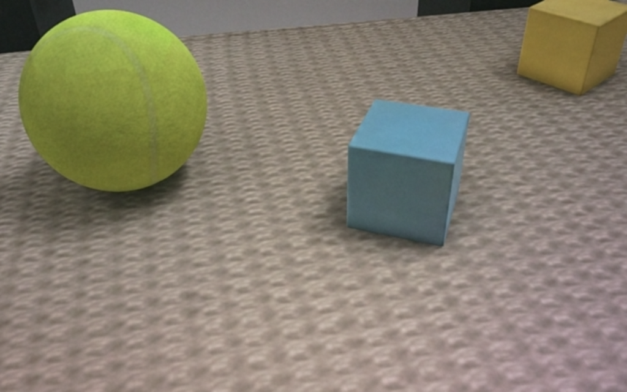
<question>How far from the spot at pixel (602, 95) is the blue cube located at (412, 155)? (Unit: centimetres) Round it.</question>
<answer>16 centimeters</answer>
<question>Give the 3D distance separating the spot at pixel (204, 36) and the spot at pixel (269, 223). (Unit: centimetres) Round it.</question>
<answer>19 centimeters</answer>
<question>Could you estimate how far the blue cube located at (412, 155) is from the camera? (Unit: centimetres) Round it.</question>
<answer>20 centimeters</answer>
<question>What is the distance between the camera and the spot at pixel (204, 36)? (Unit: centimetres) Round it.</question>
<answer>37 centimeters</answer>
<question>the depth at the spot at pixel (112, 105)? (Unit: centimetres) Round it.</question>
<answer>20 centimeters</answer>
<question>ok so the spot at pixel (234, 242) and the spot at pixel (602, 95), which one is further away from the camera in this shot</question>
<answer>The spot at pixel (602, 95)</answer>
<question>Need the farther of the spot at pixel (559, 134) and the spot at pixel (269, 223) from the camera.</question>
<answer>The spot at pixel (559, 134)</answer>
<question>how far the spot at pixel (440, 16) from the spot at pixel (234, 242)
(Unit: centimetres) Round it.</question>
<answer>25 centimeters</answer>
